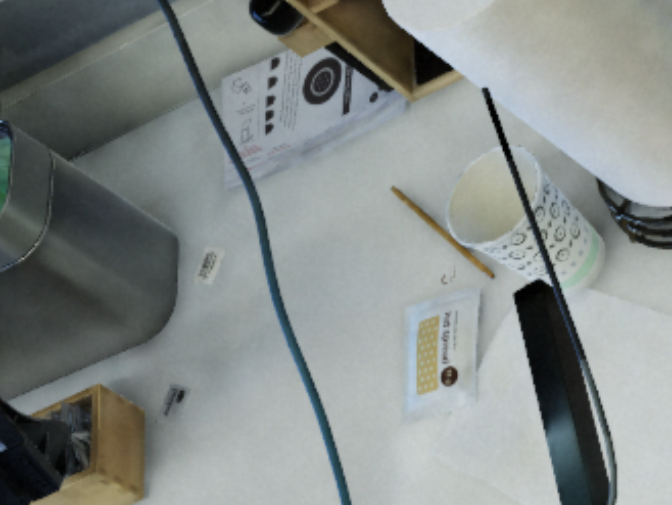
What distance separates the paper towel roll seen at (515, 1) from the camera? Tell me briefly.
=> The depth is 1.73 m.
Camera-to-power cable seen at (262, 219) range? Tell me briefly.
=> Estimated at 2.08 m.
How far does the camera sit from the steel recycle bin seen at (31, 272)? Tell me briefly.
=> I'd say 2.21 m.
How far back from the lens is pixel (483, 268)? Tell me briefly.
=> I'd say 2.07 m.
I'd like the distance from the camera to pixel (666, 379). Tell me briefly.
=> Roughly 1.90 m.
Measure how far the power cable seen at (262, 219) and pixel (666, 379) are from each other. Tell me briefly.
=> Estimated: 0.37 m.
